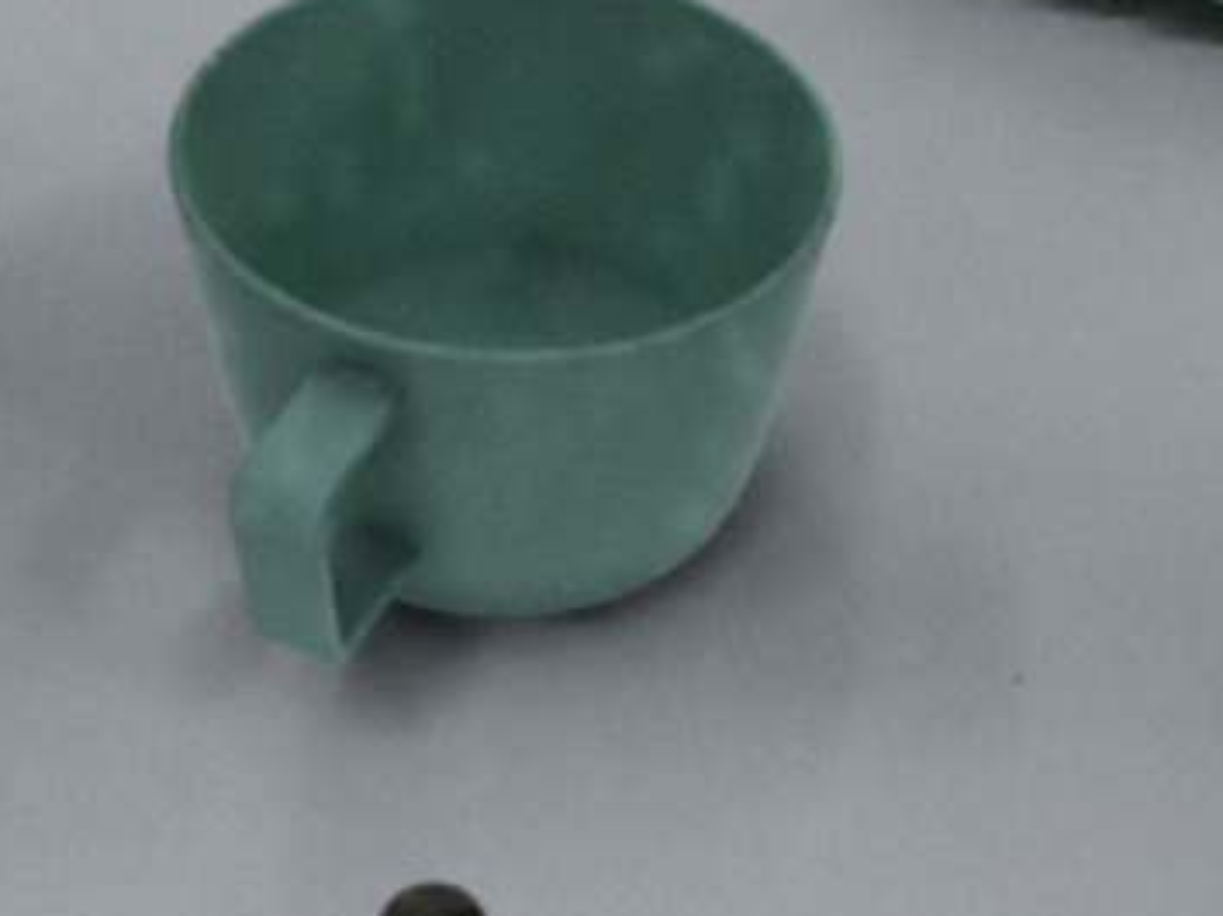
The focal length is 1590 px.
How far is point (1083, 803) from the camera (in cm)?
30.1
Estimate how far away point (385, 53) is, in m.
0.345
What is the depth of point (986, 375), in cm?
38.1
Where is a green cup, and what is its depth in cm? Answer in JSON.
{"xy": [620, 278], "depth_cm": 38.3}
